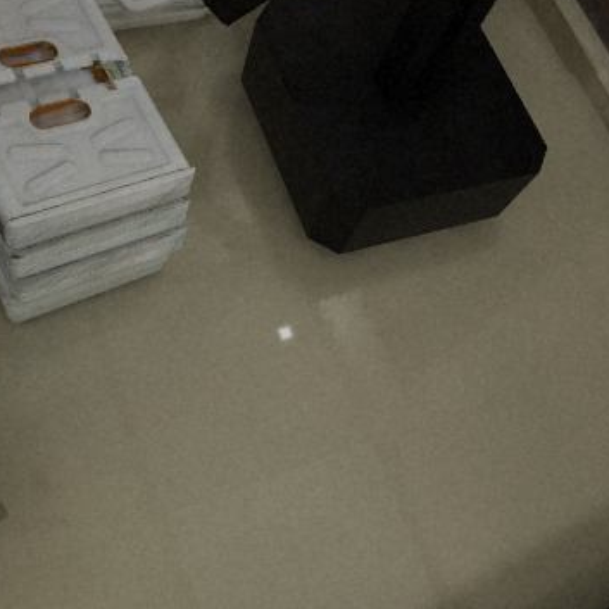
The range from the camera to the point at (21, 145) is 1.24 m.
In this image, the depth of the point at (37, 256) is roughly 1.27 m.
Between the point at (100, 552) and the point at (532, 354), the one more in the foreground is the point at (100, 552).
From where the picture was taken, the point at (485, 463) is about 1.68 m away.
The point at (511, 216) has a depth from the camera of 2.00 m.
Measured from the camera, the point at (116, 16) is 1.86 m away.
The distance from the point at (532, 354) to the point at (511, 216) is 0.41 m.
